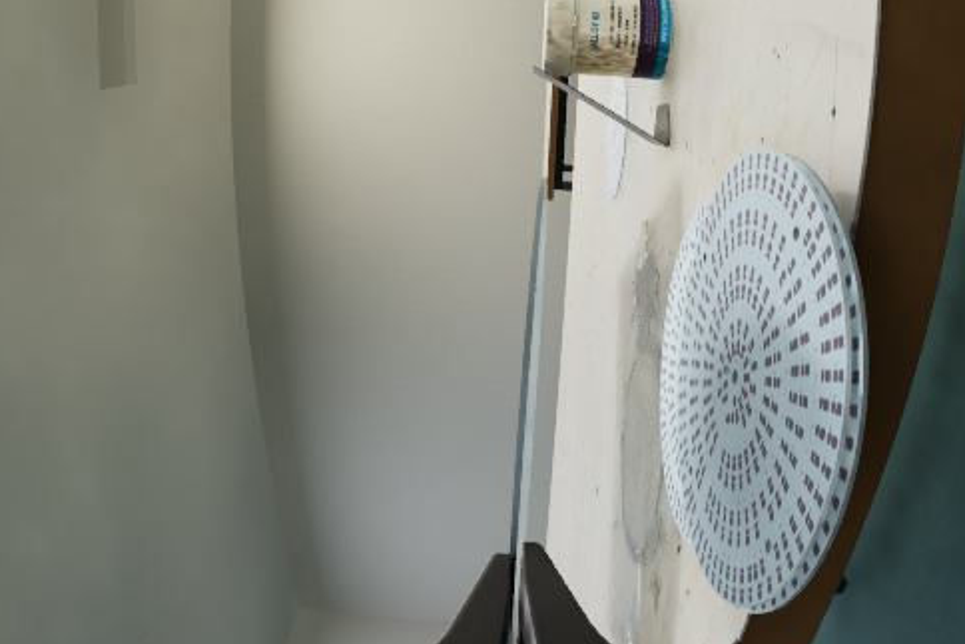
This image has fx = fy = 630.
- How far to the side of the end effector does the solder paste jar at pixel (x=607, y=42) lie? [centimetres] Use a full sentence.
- The horizontal offset in the image from the tool tip to the solder paste jar at pixel (x=607, y=42) is 4.8 cm right.
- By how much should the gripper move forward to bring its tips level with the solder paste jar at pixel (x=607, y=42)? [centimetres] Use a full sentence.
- The along-axis distance from the fingertips to the solder paste jar at pixel (x=607, y=42) works out to 29.1 cm.
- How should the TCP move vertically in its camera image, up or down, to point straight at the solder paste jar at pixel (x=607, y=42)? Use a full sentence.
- For the jaws to point directly at the solder paste jar at pixel (x=607, y=42), the camera frame direction is up.
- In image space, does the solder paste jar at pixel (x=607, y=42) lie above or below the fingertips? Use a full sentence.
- The solder paste jar at pixel (x=607, y=42) appears above the fingertips in the image.
